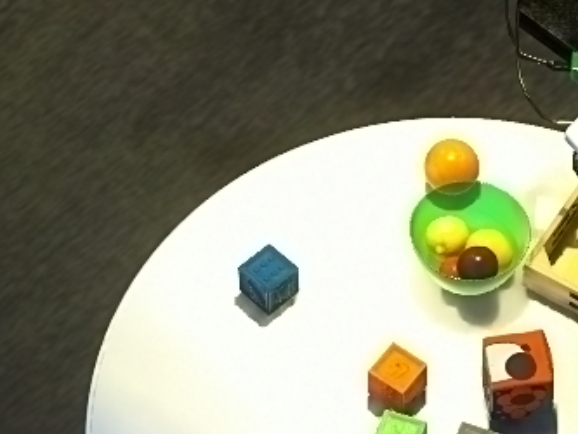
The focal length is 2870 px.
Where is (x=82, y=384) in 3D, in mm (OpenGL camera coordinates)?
(-342, -278, -4781)

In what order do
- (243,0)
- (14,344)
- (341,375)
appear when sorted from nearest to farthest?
(341,375), (14,344), (243,0)

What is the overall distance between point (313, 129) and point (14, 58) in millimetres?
553

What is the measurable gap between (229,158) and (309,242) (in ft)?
4.498

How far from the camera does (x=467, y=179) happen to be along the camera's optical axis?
365.5 cm

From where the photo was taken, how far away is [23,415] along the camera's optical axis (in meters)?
4.751

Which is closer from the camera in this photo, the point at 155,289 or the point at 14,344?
the point at 155,289

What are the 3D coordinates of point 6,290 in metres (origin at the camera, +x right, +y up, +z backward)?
(-0.477, -0.125, -4.883)

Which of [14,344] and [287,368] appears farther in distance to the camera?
[14,344]

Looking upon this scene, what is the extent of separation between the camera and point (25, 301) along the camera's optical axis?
15.982ft

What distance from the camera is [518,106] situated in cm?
507.2

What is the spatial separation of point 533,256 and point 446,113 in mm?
1502

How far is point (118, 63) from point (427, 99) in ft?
1.819

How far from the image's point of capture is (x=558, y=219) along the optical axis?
361.1 cm

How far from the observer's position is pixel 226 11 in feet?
17.050

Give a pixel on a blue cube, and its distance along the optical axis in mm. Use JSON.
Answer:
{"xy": [268, 275], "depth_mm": 3577}

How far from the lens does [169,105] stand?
508.7 cm

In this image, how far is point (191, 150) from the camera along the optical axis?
503.3cm
